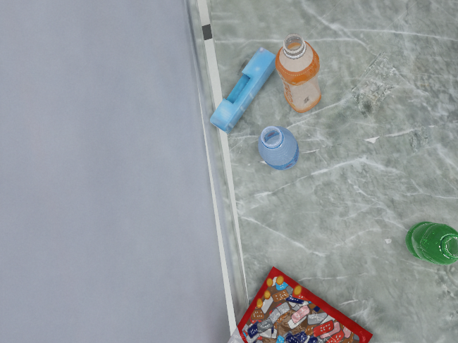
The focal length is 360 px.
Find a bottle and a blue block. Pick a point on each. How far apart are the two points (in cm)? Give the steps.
Bottle: at (299, 87), depth ≈ 55.0 cm
Blue block: at (226, 108), depth ≈ 66.5 cm
Offset in the image plane ≈ 12.6 cm
Depth offset = 66.5 − 55.0 = 11.5 cm
Total distance = √(offset in the image plane² + depth offset²) = √(12.6² + 11.5²) = 17.1 cm
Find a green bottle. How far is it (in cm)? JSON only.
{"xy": [424, 245], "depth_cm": 50.0}
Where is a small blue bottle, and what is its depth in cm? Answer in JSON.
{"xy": [276, 148], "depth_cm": 53.0}
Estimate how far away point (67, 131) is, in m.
0.341
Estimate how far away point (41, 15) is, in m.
0.335
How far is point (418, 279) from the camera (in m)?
0.595
